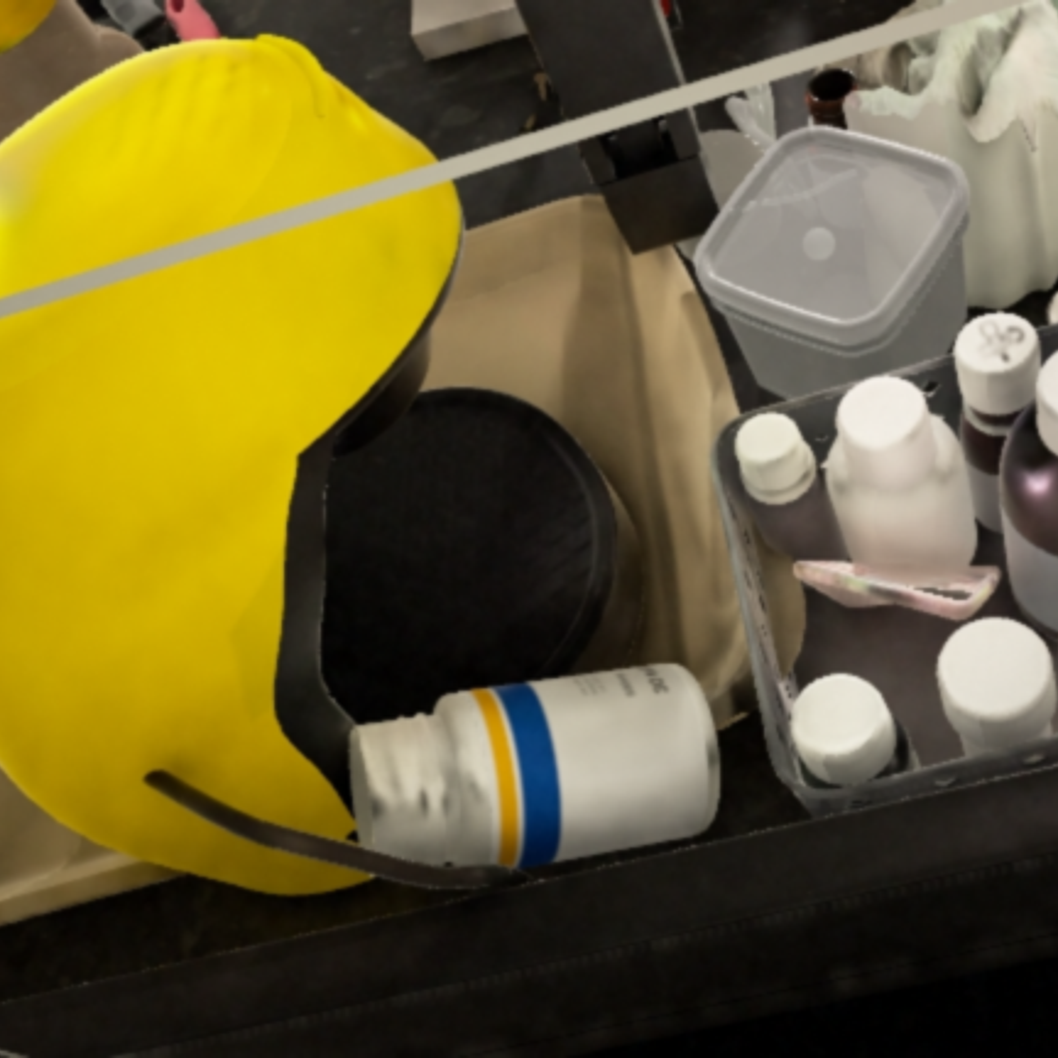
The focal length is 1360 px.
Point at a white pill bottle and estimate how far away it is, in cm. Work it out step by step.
Pixel: (552, 797)
Endpoints: (353, 799), (717, 748)
Size in the image = sqrt((717 - 353)^2 + (799 - 748)^2) = 368 px
Physical size: about 11.7 cm
Distance from the camera = focal length * physical size / size in the image = 1360 * 11.7 / 368 = 43.2 cm
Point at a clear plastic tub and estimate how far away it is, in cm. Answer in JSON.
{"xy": [907, 344], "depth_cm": 48.6}
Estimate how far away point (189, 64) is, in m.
0.344
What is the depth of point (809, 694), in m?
0.381
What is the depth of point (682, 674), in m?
0.435
